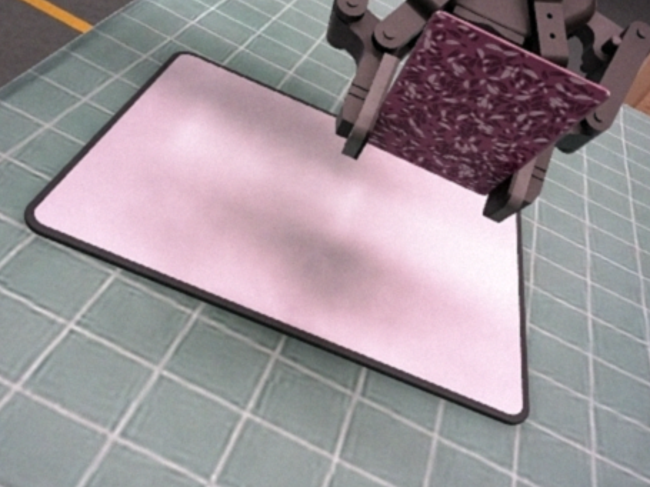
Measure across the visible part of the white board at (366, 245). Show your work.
Physical size: about 30.2 cm
Endpoints: (94, 135), (525, 310)
Size in pixels = sqrt((525 - 94)^2 + (310 - 135)^2) = 465 px
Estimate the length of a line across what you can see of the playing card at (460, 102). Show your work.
Physical size: about 5.7 cm
Endpoints: (398, 73), (549, 145)
Size in pixels = sqrt((549 - 398)^2 + (145 - 73)^2) = 167 px
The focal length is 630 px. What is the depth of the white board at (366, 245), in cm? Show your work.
Depth = focal length * physical size / size in pixels = 630 * 30.2 / 465 = 40.9 cm
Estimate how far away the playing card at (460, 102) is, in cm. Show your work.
Depth = focal length * physical size / size in pixels = 630 * 5.7 / 167 = 21.5 cm
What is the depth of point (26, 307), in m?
0.299
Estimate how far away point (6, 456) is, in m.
0.251
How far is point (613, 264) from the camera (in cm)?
50.4
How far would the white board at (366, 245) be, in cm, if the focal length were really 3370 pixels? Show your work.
Depth = focal length * physical size / size in pixels = 3370 * 30.2 / 465 = 218.9 cm
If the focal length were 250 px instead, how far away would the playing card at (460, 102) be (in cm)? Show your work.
Depth = focal length * physical size / size in pixels = 250 * 5.7 / 167 = 8.5 cm
